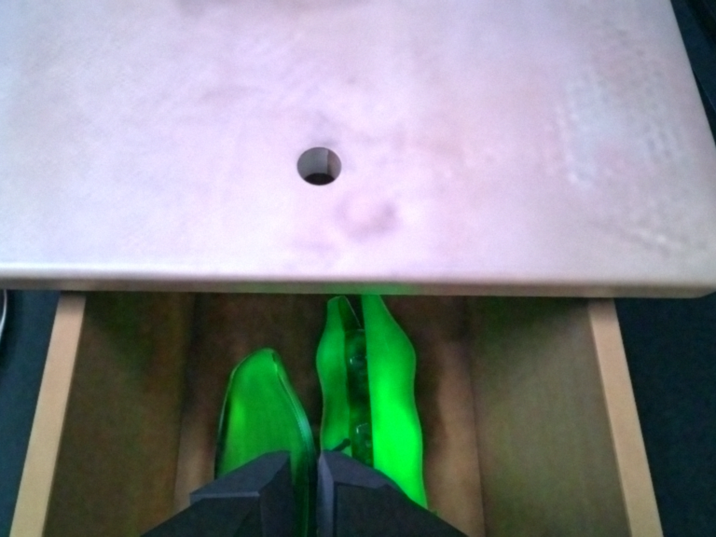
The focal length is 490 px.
Looking through the camera, pixel <502, 401> is about 0.144 meters away.
Relative to the camera, pixel <412, 535> sits at a depth of 0.061 meters.
Weighing pixel <6, 444> against pixel <436, 13> for camera distance, the nearer is pixel <436, 13>.
The z-distance from the camera to pixel <629, 326> is 0.202 meters.
The camera sees pixel <567, 208> at a depth of 0.091 meters.
The estimated depth of pixel <266, 220> from the camera is 0.086 meters.
A straight line from pixel <266, 220> to pixel <502, 401> would be 0.094 meters long.
